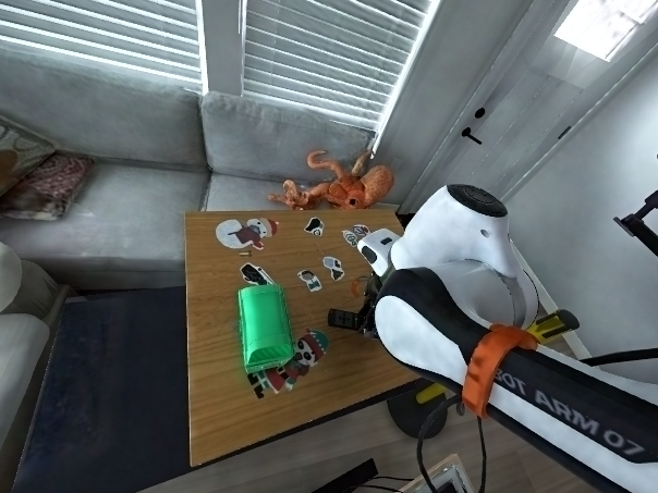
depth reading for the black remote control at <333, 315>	530 mm
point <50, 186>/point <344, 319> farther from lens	Point <50, 186>
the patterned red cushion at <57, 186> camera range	1139 mm
